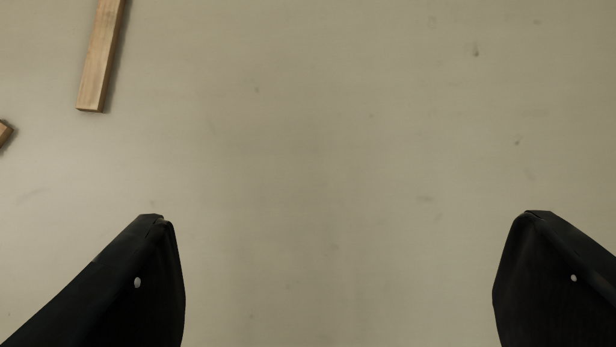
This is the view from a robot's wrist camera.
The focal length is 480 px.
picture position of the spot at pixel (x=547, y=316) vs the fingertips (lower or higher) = lower
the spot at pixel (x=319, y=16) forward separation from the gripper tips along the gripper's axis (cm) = 27.8
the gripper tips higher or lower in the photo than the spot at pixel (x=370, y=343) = higher
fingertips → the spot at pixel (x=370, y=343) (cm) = 22.9
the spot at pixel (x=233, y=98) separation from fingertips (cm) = 26.5
